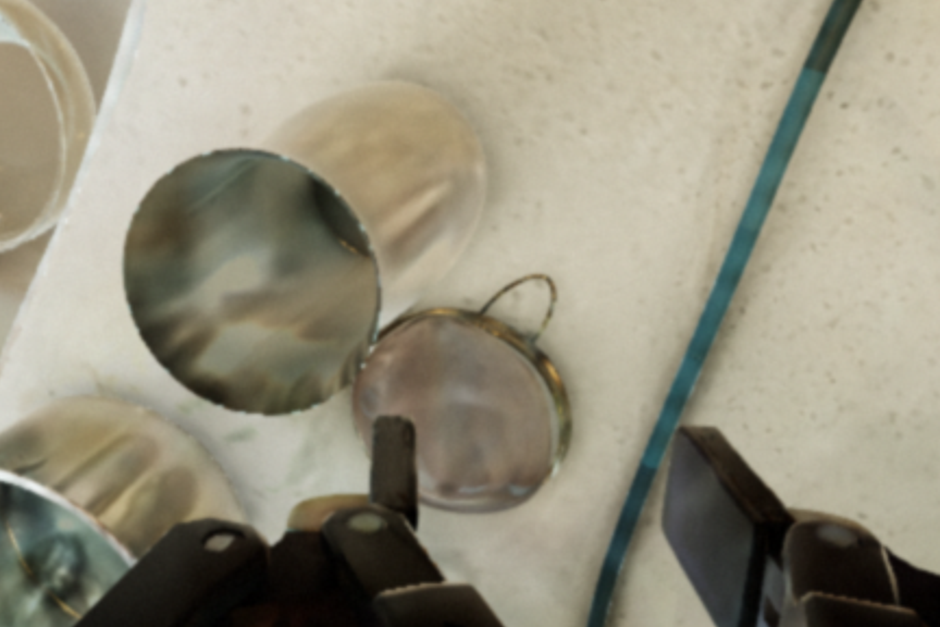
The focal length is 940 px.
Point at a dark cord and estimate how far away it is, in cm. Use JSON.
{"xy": [753, 218], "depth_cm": 34.5}
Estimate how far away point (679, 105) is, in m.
0.36
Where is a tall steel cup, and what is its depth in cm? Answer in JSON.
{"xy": [366, 197], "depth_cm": 27.4}
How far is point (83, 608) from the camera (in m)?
0.55
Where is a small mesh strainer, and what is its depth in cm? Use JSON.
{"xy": [497, 466], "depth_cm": 38.9}
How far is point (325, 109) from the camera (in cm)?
32.0
